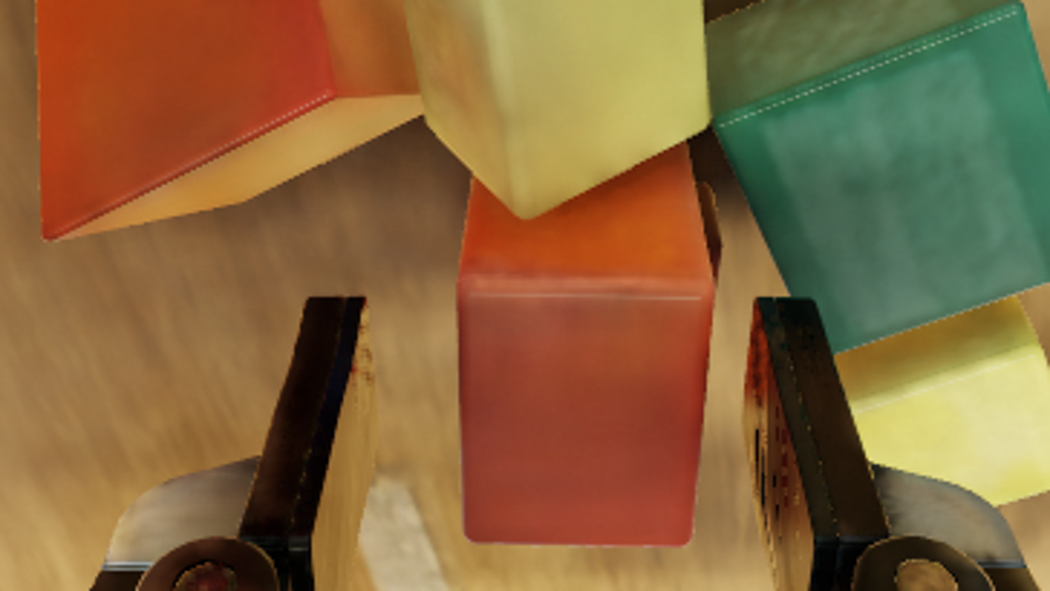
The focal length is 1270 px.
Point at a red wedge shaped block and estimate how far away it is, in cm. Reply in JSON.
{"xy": [240, 50], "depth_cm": 14.2}
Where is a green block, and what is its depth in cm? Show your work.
Pixel: (878, 188)
Edges: (741, 189), (1049, 87)
Size in pixels = sqrt((1049 - 741)^2 + (189 - 87)^2) = 324 px
Real size: about 3.7 cm
Depth = focal length * real size / size in pixels = 1270 * 3.7 / 324 = 14.5 cm
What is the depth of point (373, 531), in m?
0.225
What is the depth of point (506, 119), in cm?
13.4
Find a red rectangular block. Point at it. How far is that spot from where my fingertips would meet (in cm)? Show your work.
Where the fingertips would meet: pixel (559, 353), depth: about 15.2 cm
Red rectangular block: pixel (552, 396), depth: about 13.7 cm
Ahead = object depth - fingertip depth = 13.7 - 15.2 = -1.5 cm
Right of the fingertips: about -0.1 cm
Down from the fingertips: about 0.2 cm
Total distance = sqrt(ahead^2 + right^2 + down^2) = sqrt((-1.5)^2 + (-0.1)^2 + 0.2^2) = 1.5 cm
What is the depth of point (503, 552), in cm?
22.7
